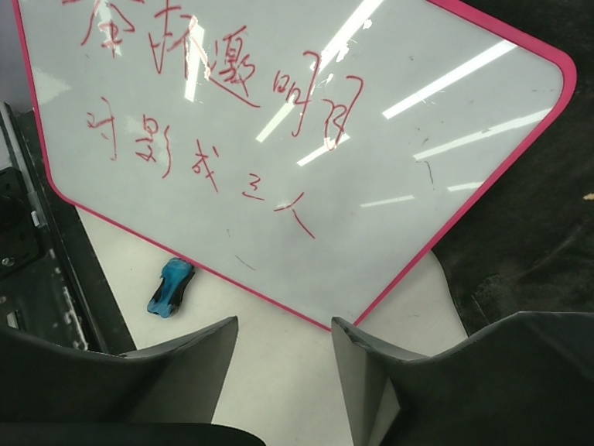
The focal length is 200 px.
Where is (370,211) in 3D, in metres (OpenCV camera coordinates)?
(0.067, -0.010, 0.182)

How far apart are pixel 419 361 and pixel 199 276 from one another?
0.981 feet

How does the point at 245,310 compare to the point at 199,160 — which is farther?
the point at 245,310

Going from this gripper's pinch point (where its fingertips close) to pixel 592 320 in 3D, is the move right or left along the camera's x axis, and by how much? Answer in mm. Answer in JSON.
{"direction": "right", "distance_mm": 42}

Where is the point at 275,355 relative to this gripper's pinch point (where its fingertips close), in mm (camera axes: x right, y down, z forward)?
(-18, 109, 127)

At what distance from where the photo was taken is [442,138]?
148mm

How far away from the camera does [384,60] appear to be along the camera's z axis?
0.137 metres

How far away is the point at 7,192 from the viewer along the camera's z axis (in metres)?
0.330

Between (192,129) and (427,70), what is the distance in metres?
0.191

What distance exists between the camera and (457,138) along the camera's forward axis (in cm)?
14.6

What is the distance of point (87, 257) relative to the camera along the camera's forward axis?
31.2cm

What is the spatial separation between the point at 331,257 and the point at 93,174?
11.23 inches

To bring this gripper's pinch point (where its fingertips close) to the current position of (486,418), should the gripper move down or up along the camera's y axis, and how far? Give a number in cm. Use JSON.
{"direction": "up", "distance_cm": 2.8}

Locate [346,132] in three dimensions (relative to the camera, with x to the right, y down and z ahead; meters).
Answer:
(0.040, -0.072, 0.160)

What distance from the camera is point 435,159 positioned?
0.508 ft

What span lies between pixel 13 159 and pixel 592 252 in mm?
818

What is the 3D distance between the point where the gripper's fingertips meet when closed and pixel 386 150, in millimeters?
142

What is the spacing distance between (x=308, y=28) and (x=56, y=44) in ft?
0.742

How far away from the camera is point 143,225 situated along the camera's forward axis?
0.818 feet

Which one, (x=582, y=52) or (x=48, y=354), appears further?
(x=582, y=52)

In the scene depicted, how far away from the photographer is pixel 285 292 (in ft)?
0.807

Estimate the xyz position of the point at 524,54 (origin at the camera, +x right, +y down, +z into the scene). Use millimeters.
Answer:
(138, -102, 122)

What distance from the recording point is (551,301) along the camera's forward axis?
20.1 cm

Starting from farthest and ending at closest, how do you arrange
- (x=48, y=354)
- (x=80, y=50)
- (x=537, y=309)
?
(x=537, y=309), (x=80, y=50), (x=48, y=354)

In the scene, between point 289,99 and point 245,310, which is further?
point 245,310

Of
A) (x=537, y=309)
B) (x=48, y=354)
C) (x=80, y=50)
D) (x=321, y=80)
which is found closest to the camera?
(x=48, y=354)

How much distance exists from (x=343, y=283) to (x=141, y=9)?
0.966ft
